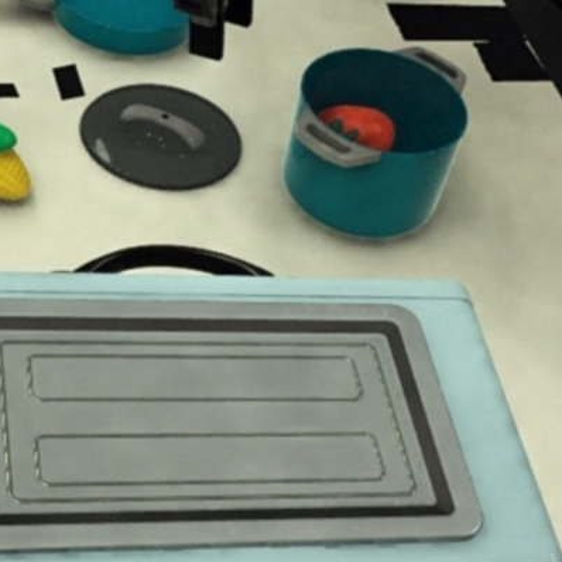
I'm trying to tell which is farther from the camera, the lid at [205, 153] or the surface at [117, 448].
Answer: the lid at [205, 153]
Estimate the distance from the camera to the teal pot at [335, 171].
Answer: 105.2 centimetres
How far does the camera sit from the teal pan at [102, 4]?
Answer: 122.4 centimetres
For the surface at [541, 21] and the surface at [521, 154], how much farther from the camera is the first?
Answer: 154.3 centimetres
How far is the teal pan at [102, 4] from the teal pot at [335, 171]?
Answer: 27.7 centimetres
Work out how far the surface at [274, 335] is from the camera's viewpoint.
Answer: 72.0 centimetres
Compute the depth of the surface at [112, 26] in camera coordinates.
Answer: 120.7 centimetres
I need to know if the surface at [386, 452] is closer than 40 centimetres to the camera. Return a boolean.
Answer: false
